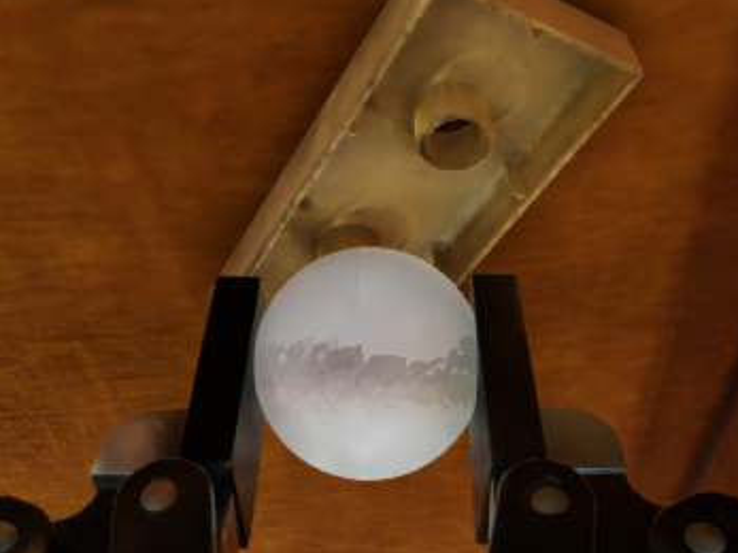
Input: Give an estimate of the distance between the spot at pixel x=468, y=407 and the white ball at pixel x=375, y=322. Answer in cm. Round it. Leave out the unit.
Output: 2
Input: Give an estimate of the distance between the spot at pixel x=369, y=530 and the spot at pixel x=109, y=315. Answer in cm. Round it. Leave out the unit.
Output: 12
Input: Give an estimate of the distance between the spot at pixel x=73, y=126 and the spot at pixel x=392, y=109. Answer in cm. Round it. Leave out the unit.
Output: 6
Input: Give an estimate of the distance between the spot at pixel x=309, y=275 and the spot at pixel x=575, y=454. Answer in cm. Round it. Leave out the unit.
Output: 5
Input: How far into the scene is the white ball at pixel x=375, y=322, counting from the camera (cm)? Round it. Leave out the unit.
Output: 13
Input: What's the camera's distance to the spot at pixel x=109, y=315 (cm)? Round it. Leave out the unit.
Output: 20
